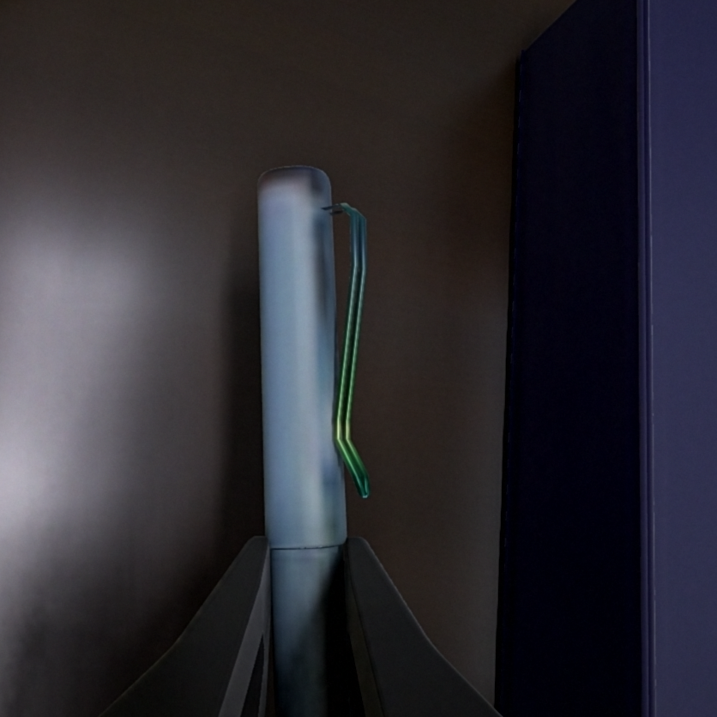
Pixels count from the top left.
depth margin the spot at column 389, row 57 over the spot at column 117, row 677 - 5 cm.
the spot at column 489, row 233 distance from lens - 20 cm.
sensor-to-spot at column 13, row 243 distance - 14 cm.
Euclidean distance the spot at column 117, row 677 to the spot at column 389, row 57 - 18 cm.
